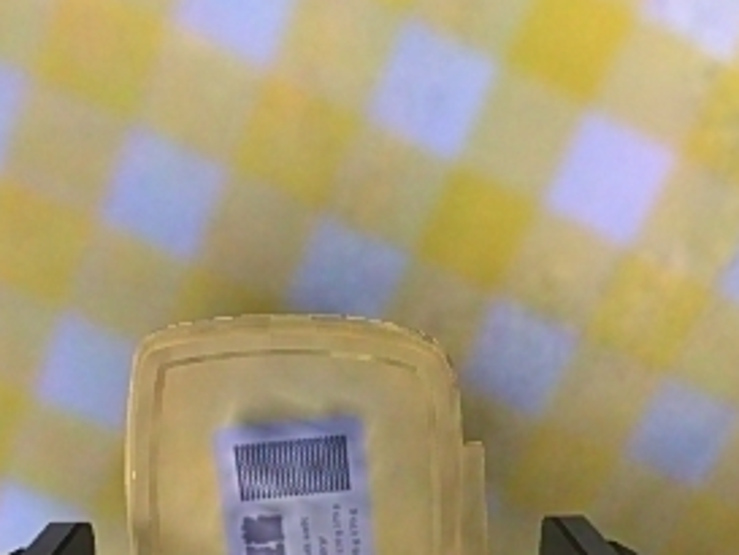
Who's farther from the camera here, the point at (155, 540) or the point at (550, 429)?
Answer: point at (550, 429)
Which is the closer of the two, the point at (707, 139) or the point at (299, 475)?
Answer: point at (299, 475)
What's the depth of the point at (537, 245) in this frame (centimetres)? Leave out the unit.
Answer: 21.9
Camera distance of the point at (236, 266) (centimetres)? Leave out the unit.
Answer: 21.3
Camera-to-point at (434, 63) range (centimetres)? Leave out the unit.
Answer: 21.3
